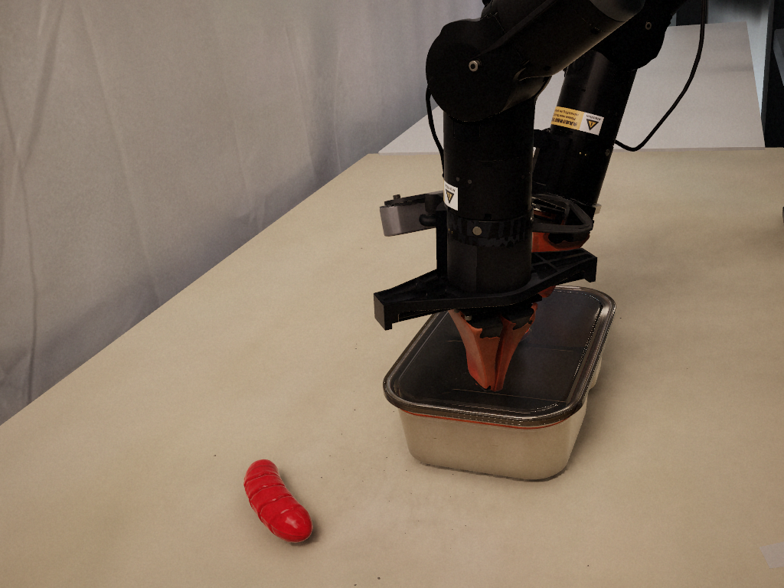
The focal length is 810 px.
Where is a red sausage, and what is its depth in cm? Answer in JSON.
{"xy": [280, 500], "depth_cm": 57.2}
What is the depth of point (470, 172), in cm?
50.1
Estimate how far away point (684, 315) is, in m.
0.81
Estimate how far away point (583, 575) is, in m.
0.51
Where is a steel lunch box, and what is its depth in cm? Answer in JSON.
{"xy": [495, 445], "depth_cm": 59.3}
